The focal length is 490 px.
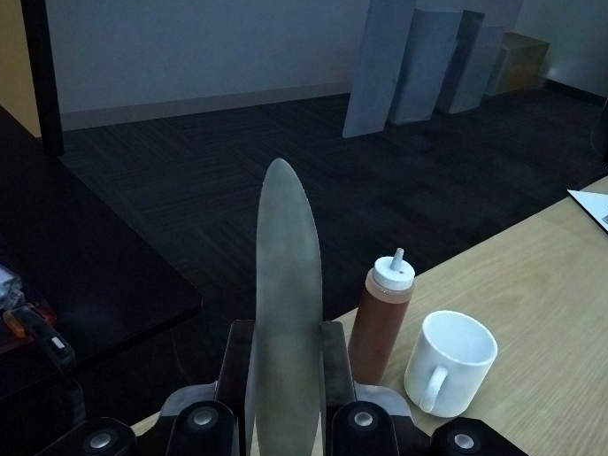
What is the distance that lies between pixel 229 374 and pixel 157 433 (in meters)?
0.020

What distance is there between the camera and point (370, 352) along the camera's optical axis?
0.511m

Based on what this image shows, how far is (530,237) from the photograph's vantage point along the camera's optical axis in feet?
2.931

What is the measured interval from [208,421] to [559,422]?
57.3cm

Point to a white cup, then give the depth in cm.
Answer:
(462,366), 47.4 cm

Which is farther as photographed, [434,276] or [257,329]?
[434,276]

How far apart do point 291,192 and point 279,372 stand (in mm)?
54

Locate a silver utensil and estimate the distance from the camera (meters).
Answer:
(295, 417), 0.147 meters

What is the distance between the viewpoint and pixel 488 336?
515mm

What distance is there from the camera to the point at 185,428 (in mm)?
93

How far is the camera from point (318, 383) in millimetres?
144

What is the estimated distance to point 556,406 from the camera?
0.563 m

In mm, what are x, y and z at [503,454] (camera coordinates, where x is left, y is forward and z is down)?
(-36, 88, 41)

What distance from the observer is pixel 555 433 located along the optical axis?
531 millimetres

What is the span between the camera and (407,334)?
2.061 feet

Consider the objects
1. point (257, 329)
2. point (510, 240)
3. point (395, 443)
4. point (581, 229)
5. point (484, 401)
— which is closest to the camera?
point (395, 443)

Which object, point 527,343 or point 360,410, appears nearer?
point 360,410

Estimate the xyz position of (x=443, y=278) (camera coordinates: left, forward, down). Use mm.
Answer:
(-214, 745, 77)

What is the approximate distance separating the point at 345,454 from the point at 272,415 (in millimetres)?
64

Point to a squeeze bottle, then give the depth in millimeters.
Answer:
(382, 317), 484 millimeters
